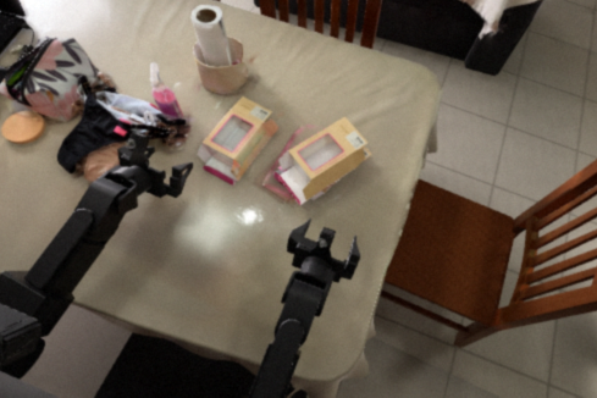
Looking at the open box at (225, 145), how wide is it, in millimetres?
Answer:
124
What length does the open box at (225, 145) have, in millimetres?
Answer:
213
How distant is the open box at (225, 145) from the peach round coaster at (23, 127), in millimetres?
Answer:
492
